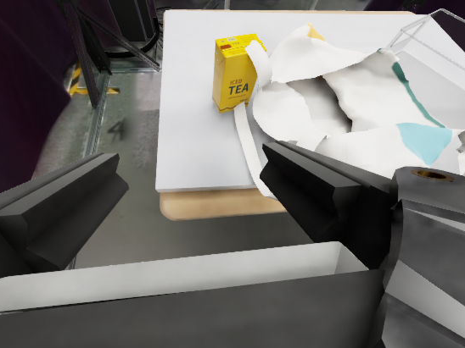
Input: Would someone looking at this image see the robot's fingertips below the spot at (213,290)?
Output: no
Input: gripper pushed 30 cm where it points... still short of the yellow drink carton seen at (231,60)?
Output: no
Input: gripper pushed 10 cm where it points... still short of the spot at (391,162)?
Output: no
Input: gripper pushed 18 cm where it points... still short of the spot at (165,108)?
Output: yes
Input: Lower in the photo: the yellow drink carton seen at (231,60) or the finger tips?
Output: the finger tips
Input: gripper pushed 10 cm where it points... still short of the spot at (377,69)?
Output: yes
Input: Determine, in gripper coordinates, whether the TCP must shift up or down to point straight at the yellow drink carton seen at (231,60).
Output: up
